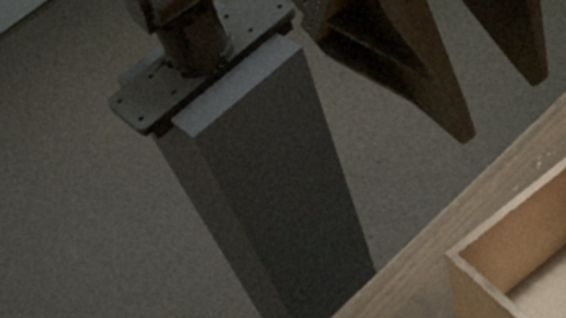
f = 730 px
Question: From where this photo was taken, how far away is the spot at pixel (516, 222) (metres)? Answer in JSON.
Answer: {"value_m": 0.43}

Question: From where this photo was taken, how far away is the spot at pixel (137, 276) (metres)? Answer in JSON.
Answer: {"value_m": 1.68}

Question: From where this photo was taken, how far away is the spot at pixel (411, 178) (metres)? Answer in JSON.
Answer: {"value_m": 1.65}

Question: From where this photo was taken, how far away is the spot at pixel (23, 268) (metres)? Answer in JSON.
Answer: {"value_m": 1.79}

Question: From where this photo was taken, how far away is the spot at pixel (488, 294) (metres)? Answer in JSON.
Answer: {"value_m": 0.39}

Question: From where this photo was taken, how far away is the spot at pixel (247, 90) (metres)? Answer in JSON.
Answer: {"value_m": 0.68}

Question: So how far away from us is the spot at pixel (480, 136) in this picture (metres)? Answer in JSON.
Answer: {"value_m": 1.68}

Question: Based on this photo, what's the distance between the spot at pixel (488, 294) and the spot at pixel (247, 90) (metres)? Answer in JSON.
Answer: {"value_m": 0.35}

